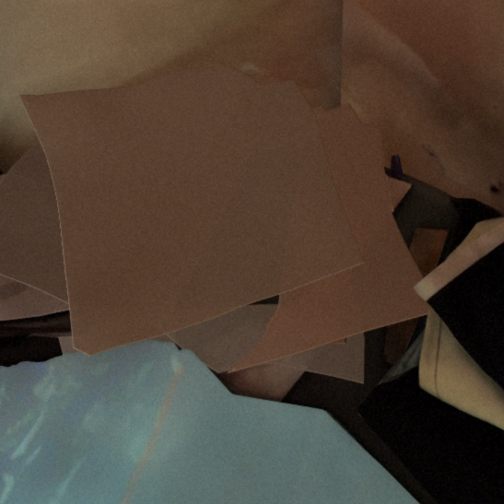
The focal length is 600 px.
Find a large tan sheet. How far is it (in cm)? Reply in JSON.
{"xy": [245, 224], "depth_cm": 58.7}
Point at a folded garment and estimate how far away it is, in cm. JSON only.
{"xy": [443, 279], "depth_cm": 43.9}
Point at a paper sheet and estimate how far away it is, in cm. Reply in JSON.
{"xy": [395, 188], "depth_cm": 60.7}
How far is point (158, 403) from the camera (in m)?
0.558
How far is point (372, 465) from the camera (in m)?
0.510
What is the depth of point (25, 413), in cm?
57.2
